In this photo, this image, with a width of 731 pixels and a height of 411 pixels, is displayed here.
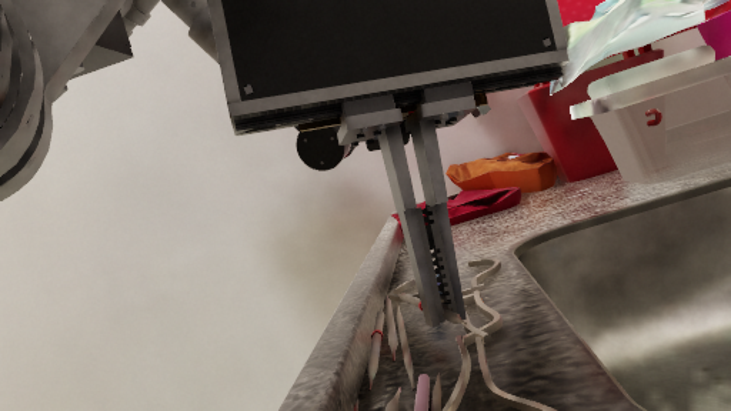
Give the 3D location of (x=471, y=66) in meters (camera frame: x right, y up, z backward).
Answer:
(0.049, 0.064, -0.288)

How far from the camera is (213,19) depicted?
272 mm

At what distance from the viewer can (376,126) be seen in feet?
0.930

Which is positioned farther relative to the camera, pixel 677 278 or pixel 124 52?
pixel 124 52

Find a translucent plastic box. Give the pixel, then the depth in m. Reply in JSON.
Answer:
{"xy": [674, 132], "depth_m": 0.553}

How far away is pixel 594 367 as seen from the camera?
0.226 meters

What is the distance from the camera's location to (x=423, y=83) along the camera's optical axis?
0.284 m

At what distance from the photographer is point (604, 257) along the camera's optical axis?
1.670 ft

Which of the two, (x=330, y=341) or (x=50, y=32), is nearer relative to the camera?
(x=50, y=32)

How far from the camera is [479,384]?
0.244 m

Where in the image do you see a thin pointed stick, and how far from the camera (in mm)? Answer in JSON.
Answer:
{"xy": [370, 366], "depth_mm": 290}

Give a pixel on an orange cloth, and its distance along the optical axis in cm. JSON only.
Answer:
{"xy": [540, 167], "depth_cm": 77.5}

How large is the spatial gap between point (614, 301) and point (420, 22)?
32.8 centimetres

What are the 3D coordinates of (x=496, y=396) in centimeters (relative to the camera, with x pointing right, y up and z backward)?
(4.6, -6.7, -22.1)

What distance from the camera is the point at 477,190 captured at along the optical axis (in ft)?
2.772

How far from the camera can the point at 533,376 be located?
0.773ft

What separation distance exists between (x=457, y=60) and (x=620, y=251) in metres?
0.294

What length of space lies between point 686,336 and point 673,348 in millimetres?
16

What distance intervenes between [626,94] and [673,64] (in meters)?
0.096

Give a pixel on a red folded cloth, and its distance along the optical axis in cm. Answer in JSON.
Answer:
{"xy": [469, 203], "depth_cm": 72.6}

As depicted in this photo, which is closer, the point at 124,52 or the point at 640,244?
the point at 640,244
